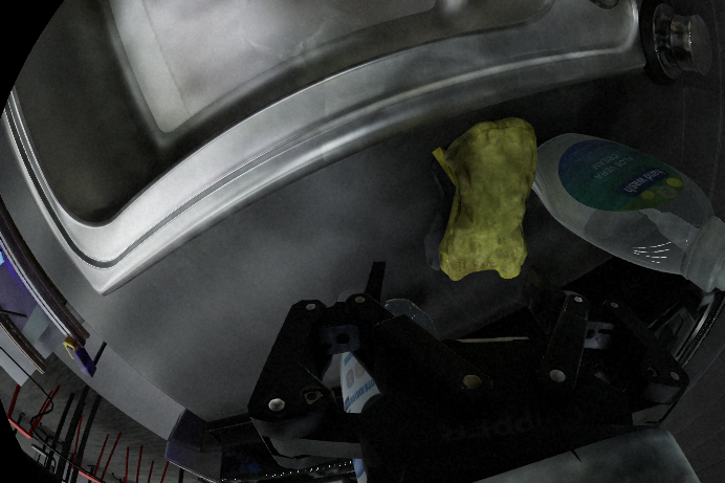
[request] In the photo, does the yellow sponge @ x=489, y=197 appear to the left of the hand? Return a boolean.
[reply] False
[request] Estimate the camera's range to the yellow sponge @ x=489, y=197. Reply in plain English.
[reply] 16.1 centimetres or so.
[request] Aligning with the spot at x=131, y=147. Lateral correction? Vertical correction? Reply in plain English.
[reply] Just 29.4 centimetres to the left and 9.9 centimetres up.
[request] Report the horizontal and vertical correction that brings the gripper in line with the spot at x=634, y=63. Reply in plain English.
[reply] Adjust 14.5 centimetres to the right and 15.4 centimetres up.
